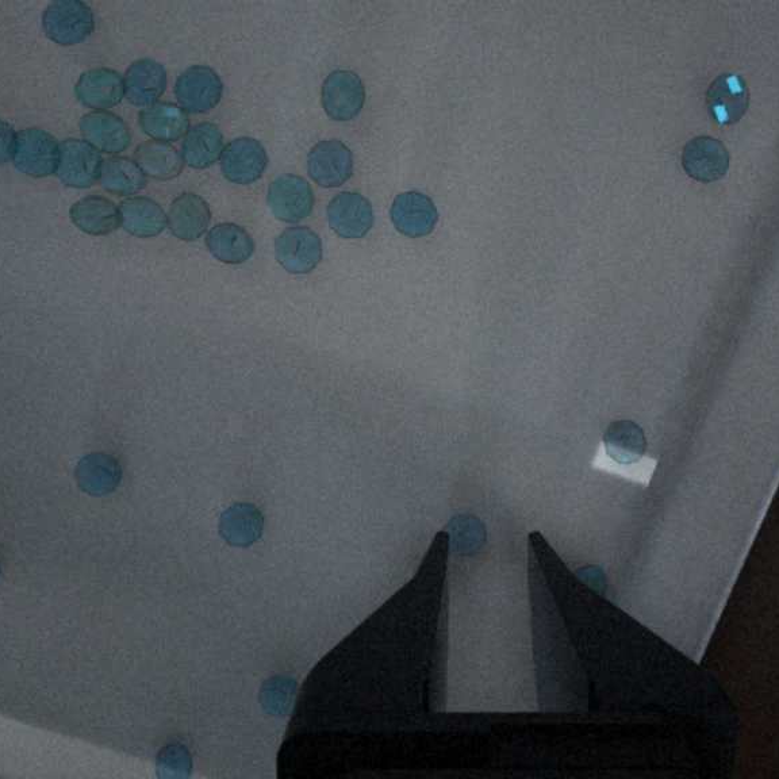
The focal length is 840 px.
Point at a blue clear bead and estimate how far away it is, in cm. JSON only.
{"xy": [468, 532], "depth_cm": 20.4}
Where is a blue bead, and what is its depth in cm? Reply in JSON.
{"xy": [291, 246], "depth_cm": 19.0}
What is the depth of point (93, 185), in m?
0.194
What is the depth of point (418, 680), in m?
0.137
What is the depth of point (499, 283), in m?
0.200
